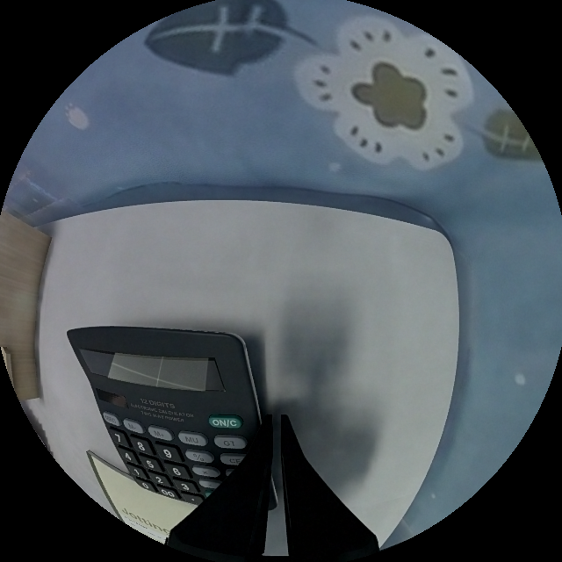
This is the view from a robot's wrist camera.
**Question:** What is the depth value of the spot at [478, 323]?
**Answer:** 10.3 centimeters

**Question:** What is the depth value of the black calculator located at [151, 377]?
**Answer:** 7.4 centimeters

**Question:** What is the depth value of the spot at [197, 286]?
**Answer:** 11.8 centimeters

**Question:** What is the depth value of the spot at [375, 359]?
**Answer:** 10.9 centimeters

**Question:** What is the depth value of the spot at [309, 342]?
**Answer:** 11.1 centimeters

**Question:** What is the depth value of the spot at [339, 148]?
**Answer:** 10.5 centimeters

